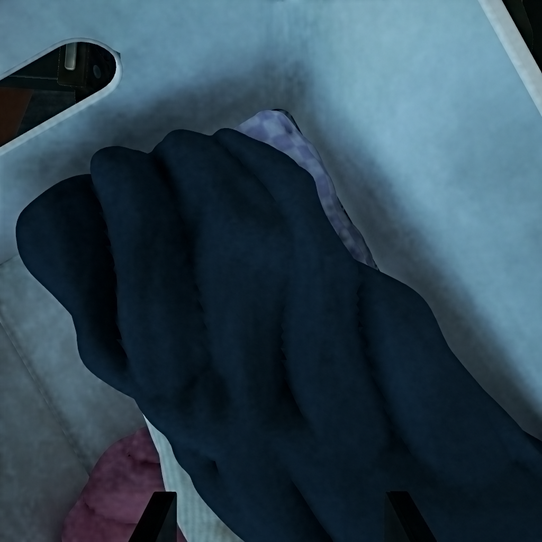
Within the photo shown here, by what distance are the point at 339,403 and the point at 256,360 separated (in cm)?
3.6

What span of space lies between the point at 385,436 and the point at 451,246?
86 mm

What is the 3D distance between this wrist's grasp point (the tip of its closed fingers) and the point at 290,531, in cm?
3.2

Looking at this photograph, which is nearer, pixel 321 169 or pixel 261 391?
pixel 261 391

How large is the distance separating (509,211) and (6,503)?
287 mm

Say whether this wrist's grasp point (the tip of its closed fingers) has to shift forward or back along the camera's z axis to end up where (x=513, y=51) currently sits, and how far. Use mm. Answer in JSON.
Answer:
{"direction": "back", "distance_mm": 24}

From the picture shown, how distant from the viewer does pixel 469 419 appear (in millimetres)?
122

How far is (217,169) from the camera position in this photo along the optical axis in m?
0.140

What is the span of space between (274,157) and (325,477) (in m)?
0.138

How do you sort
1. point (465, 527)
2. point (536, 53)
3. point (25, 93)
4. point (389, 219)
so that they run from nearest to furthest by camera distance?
point (465, 527), point (389, 219), point (536, 53), point (25, 93)

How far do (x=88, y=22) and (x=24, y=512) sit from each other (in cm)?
25.7

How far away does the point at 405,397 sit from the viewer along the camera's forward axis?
0.399 feet

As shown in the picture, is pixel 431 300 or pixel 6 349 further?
pixel 6 349

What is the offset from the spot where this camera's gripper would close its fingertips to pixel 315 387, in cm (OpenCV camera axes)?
(1.4, -3.2, 2.0)

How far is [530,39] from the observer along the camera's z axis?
0.176 metres

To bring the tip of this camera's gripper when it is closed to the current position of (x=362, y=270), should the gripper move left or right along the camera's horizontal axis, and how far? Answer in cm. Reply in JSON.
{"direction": "right", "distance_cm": 3.7}

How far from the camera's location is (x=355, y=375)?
119 mm

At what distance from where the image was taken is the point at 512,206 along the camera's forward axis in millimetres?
96

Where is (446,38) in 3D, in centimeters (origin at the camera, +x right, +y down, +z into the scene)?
(5.1, -6.7, 8.7)

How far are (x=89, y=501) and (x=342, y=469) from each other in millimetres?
167

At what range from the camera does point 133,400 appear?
233 millimetres

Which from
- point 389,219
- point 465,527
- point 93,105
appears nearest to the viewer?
point 465,527

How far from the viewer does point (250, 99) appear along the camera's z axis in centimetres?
20.0

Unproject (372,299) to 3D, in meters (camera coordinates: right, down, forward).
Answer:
(0.043, 0.012, 0.127)

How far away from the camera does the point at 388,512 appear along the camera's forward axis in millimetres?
90

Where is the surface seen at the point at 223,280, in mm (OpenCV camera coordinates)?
(-20, 4, 129)

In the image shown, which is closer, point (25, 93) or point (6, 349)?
point (6, 349)
